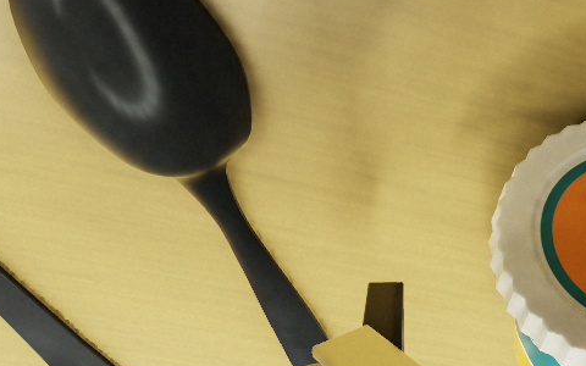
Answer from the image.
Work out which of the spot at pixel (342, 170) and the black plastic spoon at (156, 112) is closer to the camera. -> the black plastic spoon at (156, 112)
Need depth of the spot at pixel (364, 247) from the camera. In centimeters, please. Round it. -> 19 centimeters
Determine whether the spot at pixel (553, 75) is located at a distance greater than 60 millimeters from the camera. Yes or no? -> yes
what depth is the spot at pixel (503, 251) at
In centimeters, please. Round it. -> 14 centimeters
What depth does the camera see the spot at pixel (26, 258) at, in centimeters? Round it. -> 21 centimeters
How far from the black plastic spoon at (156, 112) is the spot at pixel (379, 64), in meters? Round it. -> 0.04 meters
